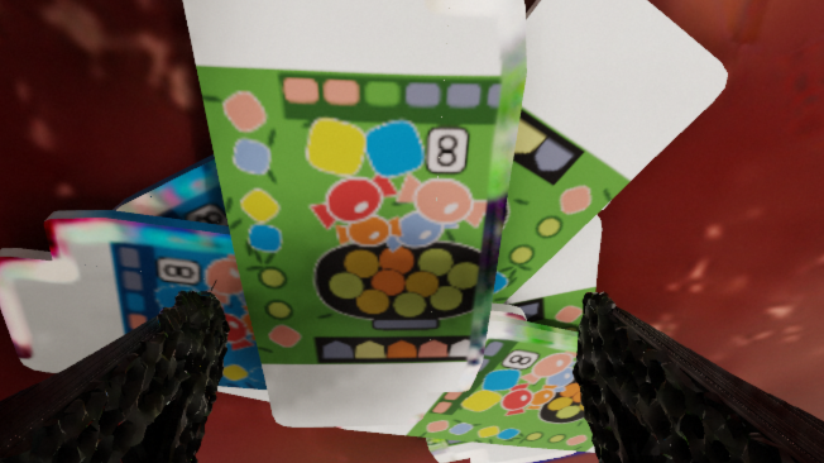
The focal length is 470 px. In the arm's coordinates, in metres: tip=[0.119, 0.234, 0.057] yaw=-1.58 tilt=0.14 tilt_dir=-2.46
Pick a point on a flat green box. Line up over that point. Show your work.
Flat green box: pixel (331, 18)
Where the gripper would land: (392, 271)
Offset right in the image ≈ -0.011 m
Offset up in the image ≈ 0.055 m
Image right, in the arm's axes = (cos(yaw), sin(yaw)) = (cos(-1.58), sin(-1.58)) = (-0.009, -1.000)
Image up, in the arm's axes = (-sin(yaw), cos(yaw)) = (1.000, -0.009)
Move = offset right × image right + offset up × image up = -0.011 × (-0.009, -1.000) + 0.055 × (1.000, -0.009) = (0.055, 0.011) m
Goal = tip + move = (0.119, 0.234) + (0.055, 0.011) = (0.174, 0.245) m
Length of the move = √(0.055² + 0.011²) = 0.056 m
Lined up before the move (within 0.02 m)? 0.056 ≥ 0.02, so no
